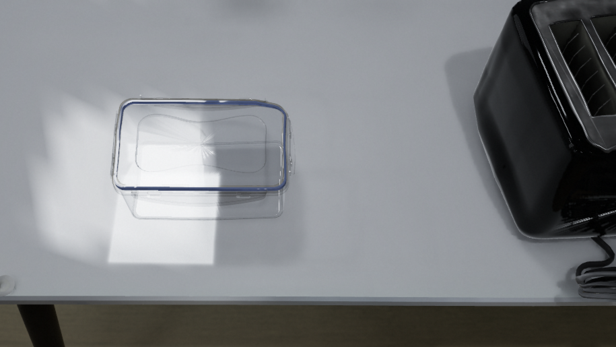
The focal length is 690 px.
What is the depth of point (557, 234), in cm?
76.9
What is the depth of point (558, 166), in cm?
68.7
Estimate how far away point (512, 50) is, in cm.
74.7
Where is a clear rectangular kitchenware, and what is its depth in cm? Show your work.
Location: (240, 145)
Opposite edges: (112, 149), (295, 153)
Size in pixels = √((295 - 112)² + (153 - 149)²) = 183 px
Actual size ≈ 20.5 cm
Depth = focal length × actual size / size in pixels = 690 × 20.5 / 183 = 77.3 cm
